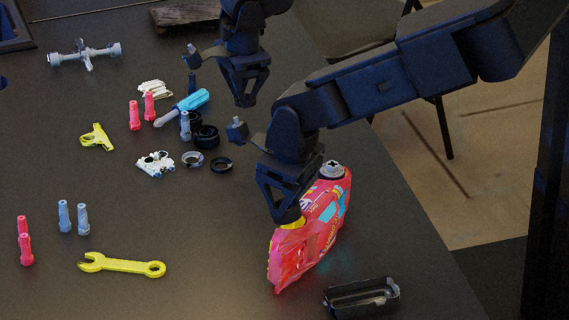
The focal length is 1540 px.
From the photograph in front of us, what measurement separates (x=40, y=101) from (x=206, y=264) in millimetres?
577

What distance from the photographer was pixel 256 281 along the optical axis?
7.721 ft

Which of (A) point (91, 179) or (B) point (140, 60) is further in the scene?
(B) point (140, 60)

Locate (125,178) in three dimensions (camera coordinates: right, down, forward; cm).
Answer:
(-26.7, 3.1, 258.3)

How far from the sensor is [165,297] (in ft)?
7.624

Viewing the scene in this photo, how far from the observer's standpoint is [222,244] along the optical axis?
2.431 metres

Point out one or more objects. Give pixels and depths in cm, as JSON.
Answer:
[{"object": "red bolt", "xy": [24, 239], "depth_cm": 236.4}, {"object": "yellow toy wrench", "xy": [132, 265], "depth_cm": 238.0}, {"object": "grey cross wrench", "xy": [111, 49], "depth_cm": 289.6}, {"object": "dark rectangular slab", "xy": [198, 15], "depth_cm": 300.0}, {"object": "black tray", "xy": [381, 296], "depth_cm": 231.9}]

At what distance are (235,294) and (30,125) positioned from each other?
1.980 feet

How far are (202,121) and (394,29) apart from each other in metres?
1.079

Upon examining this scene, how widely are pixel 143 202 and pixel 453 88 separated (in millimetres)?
658

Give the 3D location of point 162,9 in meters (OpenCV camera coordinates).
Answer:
(-0.240, -0.297, 3.032)

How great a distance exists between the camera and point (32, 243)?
2437mm

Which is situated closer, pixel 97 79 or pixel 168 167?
pixel 168 167

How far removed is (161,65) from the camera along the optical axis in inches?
113.72

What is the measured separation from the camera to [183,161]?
260.9cm

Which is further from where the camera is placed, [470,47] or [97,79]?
[97,79]

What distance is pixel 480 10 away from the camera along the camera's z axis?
2.013 meters

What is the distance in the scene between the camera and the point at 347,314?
2.270 m
